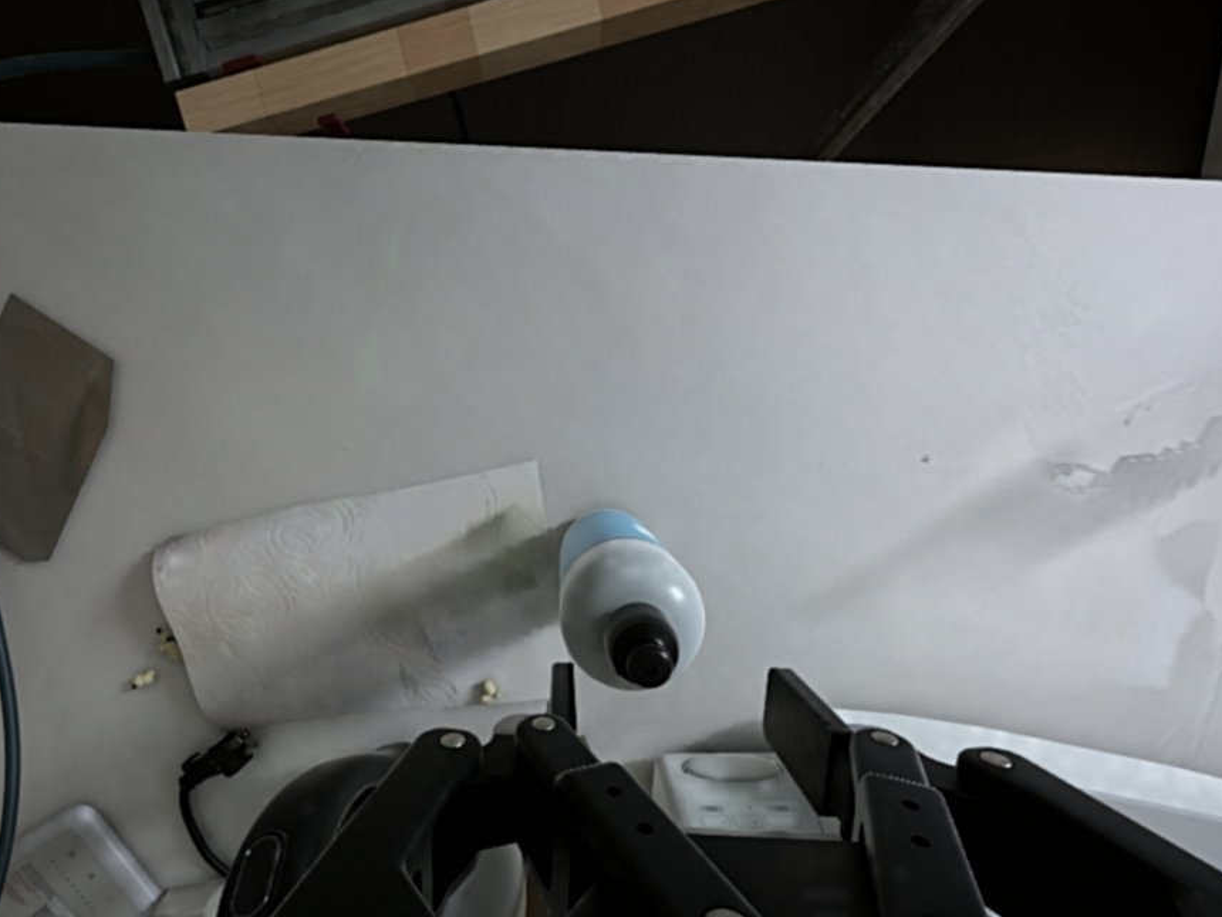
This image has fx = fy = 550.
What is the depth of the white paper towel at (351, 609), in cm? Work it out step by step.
True span ≈ 27.4 cm
Edges: (176, 637), (554, 577)
Apparent span = √((554 − 176)² + (637 − 577)²) = 383 px
Depth = focal length × true span / apparent span = 550 × 27.4 / 383 = 39.3 cm
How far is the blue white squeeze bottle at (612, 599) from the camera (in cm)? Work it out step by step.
True span ≈ 6.0 cm
Edges: (560, 599), (701, 599)
Apparent span = 701 − 560 = 141 px
Depth = focal length × true span / apparent span = 550 × 6.0 / 141 = 23.4 cm
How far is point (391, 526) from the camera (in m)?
0.398
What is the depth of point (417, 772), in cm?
10.0
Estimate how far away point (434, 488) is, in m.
0.394
